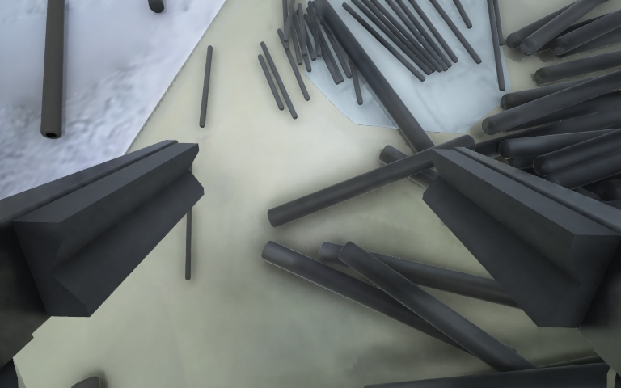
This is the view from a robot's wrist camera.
Q: Based on the wrist camera image, which vertical direction must the end effector shift to point directly at the thin dark grey rod at (208, 68)?
(A) up
(B) down
Answer:
A
Q: Based on the wrist camera image, which vertical direction must the end effector shift to point directly at the thick dark grey rod at (380, 90)?
(A) up
(B) down
Answer:
A
Q: Based on the wrist camera image, which vertical direction must the end effector shift to point directly at the surface at (415, 32)?
(A) up
(B) down
Answer:
A
Q: Based on the wrist camera image, which vertical direction must the end effector shift to point directly at the surface at (573, 18)?
(A) up
(B) down
Answer:
A
Q: Based on the wrist camera image, which vertical direction must the end effector shift to point directly at the surface at (92, 31)?
(A) up
(B) down
Answer:
A
How far must I translate sideways so my jaws align with the thin dark grey rod at (208, 68)?
(A) right by 7.5 centimetres
(B) left by 7.5 centimetres
Answer:
B
Give me the range from the camera to the thin dark grey rod at (208, 68).
(A) 91.1 centimetres
(B) 21.1 centimetres
(C) 10.1 centimetres
(D) 43.8 centimetres
Answer:
B
Robot self-check: advance 5 centimetres in gripper direction; still short of the surface at (573, 18)?
(A) Yes
(B) No
Answer:
A
